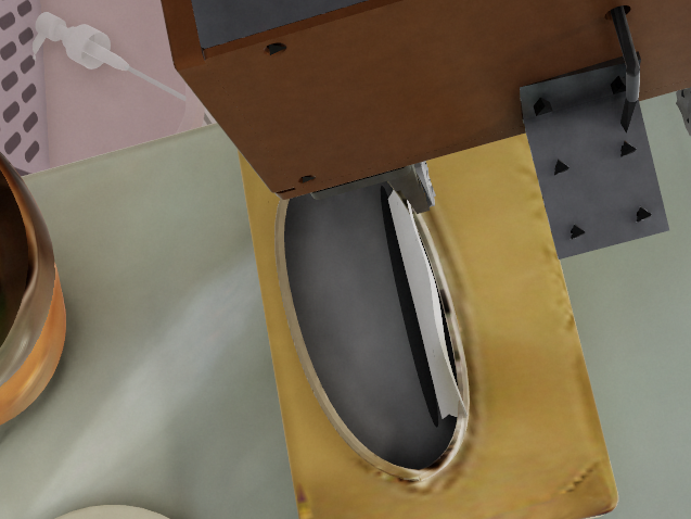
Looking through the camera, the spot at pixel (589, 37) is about 9.4 inches away.
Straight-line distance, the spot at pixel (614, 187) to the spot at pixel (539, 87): 1.3 inches.
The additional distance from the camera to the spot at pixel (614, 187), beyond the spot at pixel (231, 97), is 1.6 inches.
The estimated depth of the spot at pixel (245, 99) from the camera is 9.1 inches.
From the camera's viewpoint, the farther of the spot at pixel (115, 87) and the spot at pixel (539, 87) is the spot at pixel (115, 87).
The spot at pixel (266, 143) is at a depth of 10.0 inches.
